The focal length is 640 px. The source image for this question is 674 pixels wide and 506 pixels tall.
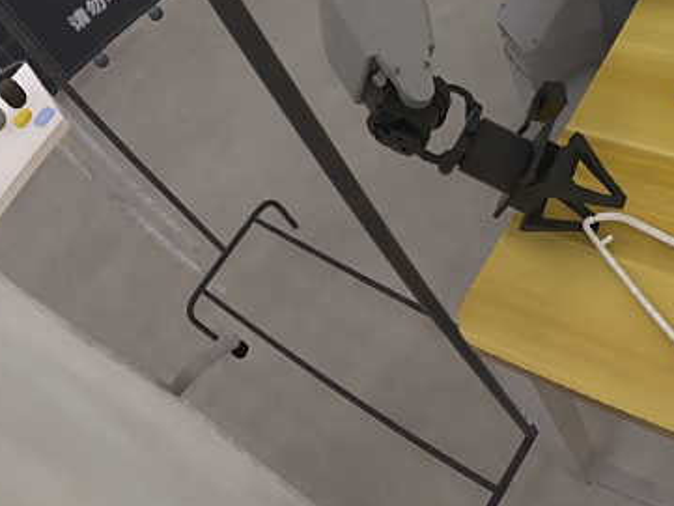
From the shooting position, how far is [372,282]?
1.424m

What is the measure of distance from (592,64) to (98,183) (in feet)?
4.198

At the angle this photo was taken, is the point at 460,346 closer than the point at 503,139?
No

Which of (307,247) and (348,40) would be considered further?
(307,247)

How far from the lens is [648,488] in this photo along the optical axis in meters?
1.002

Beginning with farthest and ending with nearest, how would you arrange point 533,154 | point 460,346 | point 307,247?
point 307,247, point 460,346, point 533,154

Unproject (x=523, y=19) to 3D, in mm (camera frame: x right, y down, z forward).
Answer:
(424, -545, 1370)

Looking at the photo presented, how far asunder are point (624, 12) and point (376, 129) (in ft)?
2.720

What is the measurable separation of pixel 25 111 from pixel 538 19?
3.779 feet

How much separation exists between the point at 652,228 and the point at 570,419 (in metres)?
0.385

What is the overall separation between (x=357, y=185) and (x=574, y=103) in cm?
100.9

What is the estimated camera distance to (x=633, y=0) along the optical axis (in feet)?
3.563

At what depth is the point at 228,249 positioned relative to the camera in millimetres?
1694

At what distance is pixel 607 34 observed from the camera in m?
1.257

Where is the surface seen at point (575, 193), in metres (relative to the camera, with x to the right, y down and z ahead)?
(0.208, -0.052, 0.528)

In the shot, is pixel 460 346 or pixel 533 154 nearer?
pixel 533 154

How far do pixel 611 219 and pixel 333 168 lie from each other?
0.953 ft

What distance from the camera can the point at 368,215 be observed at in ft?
1.768

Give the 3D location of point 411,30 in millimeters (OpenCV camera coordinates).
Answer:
(66, -205, 564)

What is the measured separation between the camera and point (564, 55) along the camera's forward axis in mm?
1346

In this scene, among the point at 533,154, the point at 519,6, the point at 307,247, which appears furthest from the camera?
the point at 307,247

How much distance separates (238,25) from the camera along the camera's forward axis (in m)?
0.383

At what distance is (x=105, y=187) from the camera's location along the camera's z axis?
5.115ft
